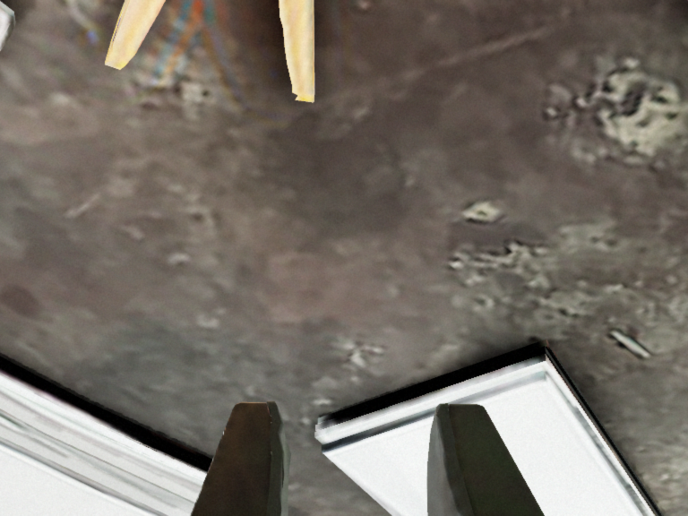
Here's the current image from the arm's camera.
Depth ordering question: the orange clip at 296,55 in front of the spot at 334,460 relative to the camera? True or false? true
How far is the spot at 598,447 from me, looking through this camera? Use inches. 8.9
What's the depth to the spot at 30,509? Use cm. 22.9
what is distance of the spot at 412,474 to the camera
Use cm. 23.0
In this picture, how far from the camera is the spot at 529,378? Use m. 0.208
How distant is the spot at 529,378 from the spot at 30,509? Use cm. 11.5
